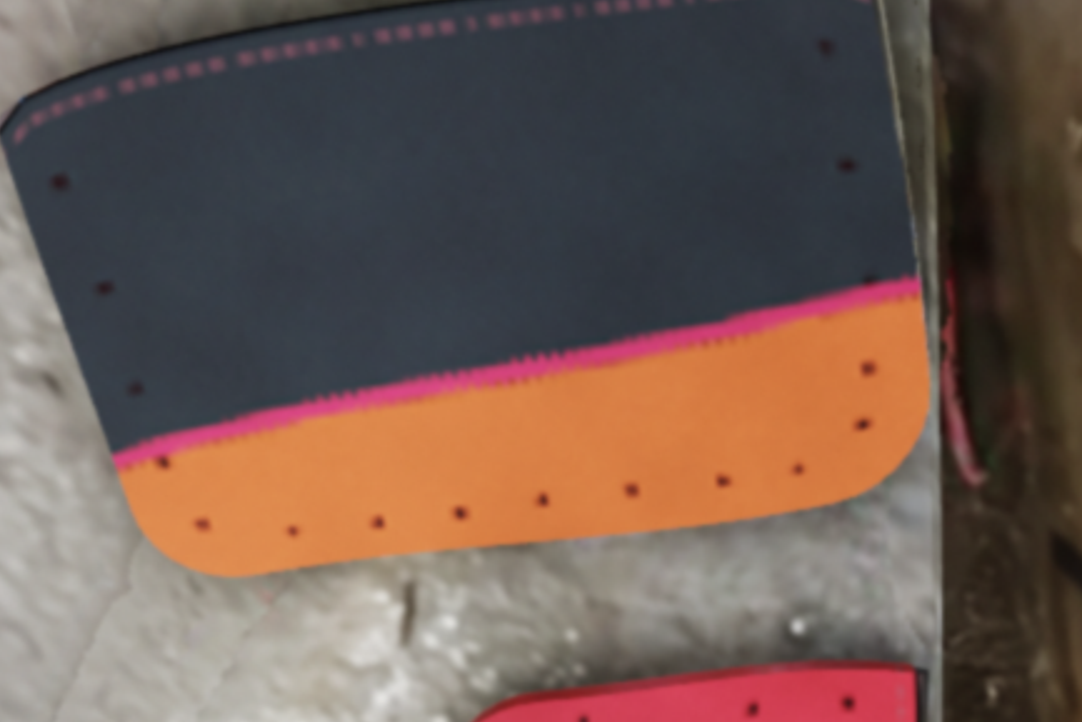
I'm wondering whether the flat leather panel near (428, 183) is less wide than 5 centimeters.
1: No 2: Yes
1
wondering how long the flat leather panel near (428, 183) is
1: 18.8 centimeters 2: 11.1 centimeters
2
